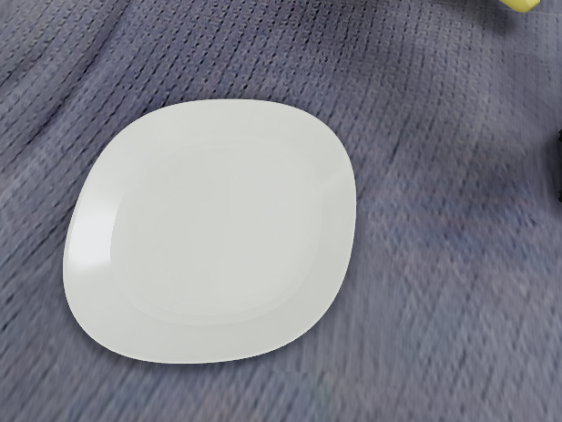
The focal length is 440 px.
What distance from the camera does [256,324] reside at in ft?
1.02

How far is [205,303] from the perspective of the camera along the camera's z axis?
325 millimetres

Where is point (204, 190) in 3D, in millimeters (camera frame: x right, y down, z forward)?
(-57, -16, 352)

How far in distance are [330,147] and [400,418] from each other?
20.0 centimetres

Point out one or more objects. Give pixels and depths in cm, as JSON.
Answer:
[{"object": "white plate", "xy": [240, 190], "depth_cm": 34.9}]

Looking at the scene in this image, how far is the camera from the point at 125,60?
400mm

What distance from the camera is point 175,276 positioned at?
13.10 inches

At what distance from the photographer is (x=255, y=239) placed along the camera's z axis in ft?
1.10

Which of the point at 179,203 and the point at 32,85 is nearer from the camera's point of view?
the point at 179,203

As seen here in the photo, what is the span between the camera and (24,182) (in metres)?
0.37

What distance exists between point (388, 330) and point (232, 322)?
110 mm

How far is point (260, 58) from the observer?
39.2 centimetres

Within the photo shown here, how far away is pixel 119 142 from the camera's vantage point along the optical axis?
0.36 meters

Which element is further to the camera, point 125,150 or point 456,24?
point 456,24

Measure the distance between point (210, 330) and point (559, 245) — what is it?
270 millimetres

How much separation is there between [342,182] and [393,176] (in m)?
0.05

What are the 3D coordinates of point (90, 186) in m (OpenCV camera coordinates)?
(-0.136, -0.019, 0.346)

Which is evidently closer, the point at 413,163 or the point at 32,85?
the point at 413,163
